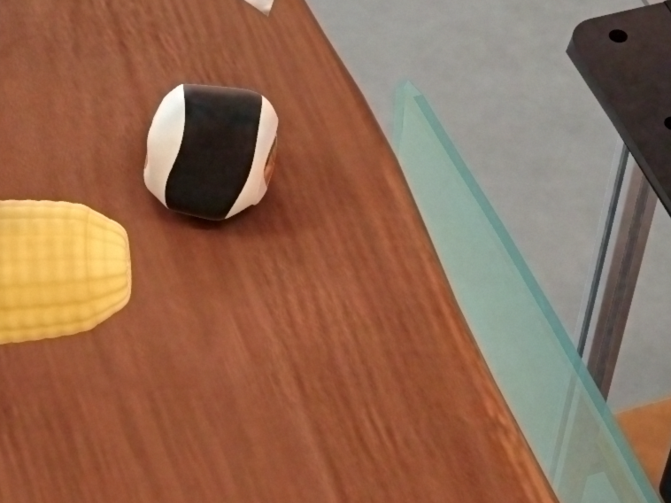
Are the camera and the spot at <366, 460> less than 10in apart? no
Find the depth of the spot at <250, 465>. roughly 22in
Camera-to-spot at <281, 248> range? roughly 24in
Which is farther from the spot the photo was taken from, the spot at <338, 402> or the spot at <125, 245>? the spot at <338, 402>
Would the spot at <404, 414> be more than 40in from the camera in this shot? no
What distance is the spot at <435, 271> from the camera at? roughly 24in
